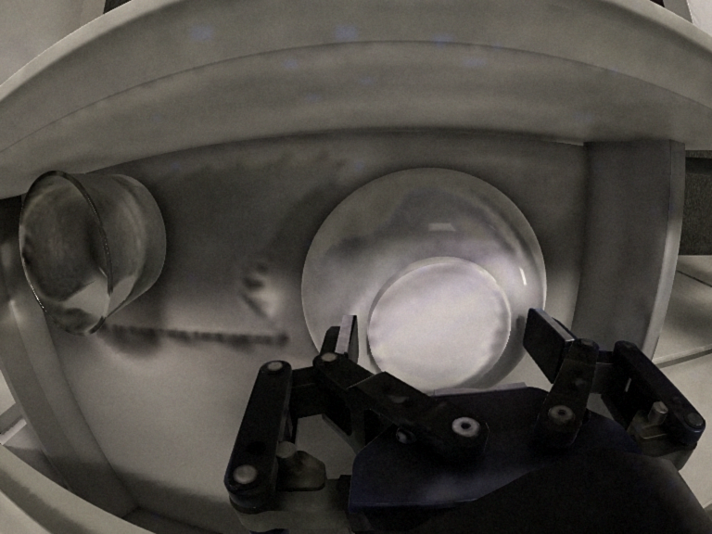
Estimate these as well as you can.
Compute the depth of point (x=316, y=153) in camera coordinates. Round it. 18 cm
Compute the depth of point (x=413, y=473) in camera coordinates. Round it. 6 cm
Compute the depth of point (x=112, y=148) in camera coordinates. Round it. 13 cm
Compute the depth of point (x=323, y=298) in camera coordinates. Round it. 17 cm
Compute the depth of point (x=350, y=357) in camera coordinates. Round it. 13 cm
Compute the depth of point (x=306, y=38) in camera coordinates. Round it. 5 cm
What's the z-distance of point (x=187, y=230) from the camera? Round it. 20 cm
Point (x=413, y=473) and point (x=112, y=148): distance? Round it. 19 cm
